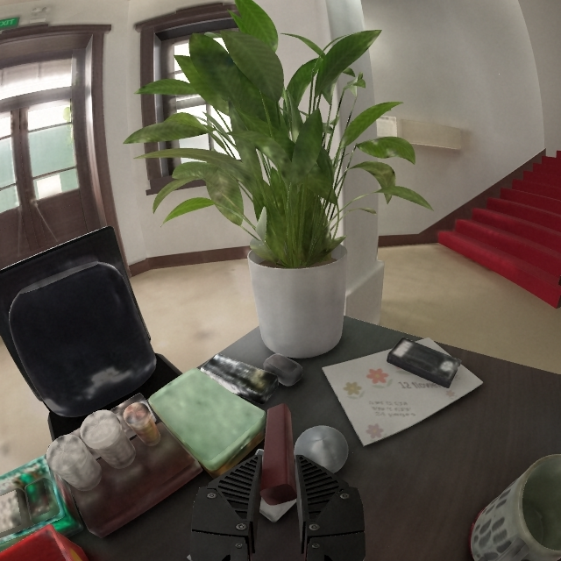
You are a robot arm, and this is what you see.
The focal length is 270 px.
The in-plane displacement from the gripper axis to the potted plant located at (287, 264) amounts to 0.01 m to the right and 0.18 m up.
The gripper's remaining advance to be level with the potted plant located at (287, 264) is 0.26 m.
